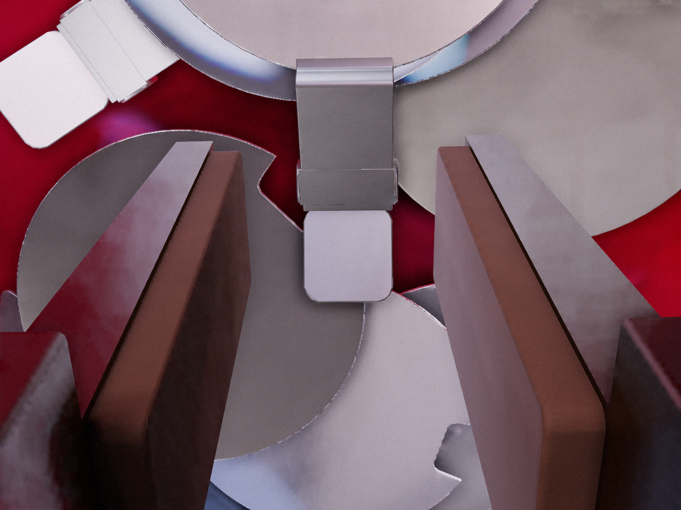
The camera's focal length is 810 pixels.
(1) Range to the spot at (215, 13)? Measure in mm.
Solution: 108 mm.
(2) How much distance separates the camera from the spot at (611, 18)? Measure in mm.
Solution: 114 mm.
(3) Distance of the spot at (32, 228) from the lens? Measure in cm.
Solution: 12.9 cm.
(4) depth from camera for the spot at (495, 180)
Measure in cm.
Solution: 7.0 cm.
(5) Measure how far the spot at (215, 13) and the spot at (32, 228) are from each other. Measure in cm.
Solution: 4.8 cm.
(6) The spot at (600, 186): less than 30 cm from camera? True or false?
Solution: True.
